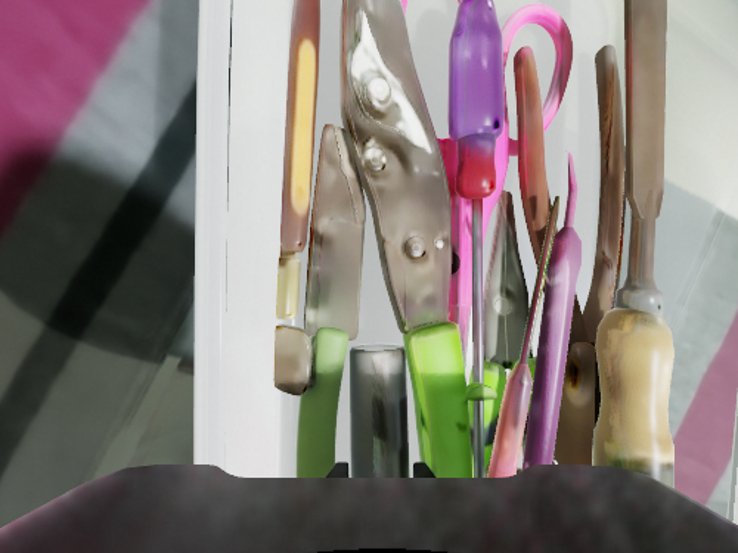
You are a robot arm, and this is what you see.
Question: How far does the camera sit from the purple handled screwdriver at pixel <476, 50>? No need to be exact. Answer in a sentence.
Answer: Seen from the camera, the purple handled screwdriver at pixel <476, 50> lies at a depth of 12 cm.

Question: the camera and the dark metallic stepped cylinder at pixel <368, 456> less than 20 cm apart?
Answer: Yes.

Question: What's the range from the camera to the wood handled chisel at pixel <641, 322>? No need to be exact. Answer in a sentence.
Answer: The z-distance from the camera to the wood handled chisel at pixel <641, 322> is 11 cm.

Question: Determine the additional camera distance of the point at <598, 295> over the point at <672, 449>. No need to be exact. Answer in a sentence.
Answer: The depth of the point at <598, 295> exceeds that of the point at <672, 449> by 3 cm.

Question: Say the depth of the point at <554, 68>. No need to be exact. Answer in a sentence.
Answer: The range from the camera to the point at <554, 68> is 15 cm.

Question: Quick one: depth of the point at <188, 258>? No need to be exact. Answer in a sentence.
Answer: In this image, the depth of the point at <188, 258> is roughly 14 cm.

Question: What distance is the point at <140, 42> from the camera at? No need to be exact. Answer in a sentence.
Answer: In this image, the depth of the point at <140, 42> is roughly 13 cm.

